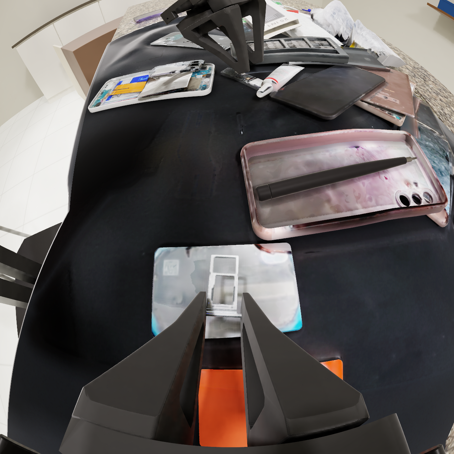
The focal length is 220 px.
Tell me if the silver sim tray seen at (222, 309) would slide into a 3 cm opening without touching the sides. Yes or no?

Yes

Which is farther from the spot the photo was taken from, the black screwdriver seen at (318, 180) or the silver sim tray seen at (222, 309)? Answer in a sentence.

It's the black screwdriver.

